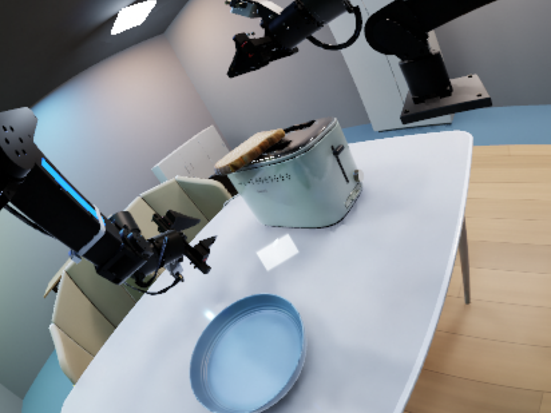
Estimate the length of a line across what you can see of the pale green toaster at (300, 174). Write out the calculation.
Physical size ≈ 20.5 cm
Edges: (278, 141), (334, 225)
Size in the image = √((334 − 278)² + (225 − 141)²) = 101 px
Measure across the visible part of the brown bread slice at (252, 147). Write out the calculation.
Physical size ≈ 16.1 cm
Edges: (216, 174), (279, 128)
Size in the image = √((279 − 216)² + (174 − 128)²) = 78 px
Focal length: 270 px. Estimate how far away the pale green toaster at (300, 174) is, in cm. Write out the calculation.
Distance = focal length × physical size ÷ size in the image = 270 × 20.5 ÷ 101 = 54.8 cm
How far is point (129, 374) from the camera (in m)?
0.438
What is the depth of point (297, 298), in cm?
43.5
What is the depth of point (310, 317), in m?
0.392
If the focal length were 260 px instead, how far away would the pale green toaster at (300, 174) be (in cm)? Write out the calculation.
Distance = focal length × physical size ÷ size in the image = 260 × 20.5 ÷ 101 = 52.8 cm
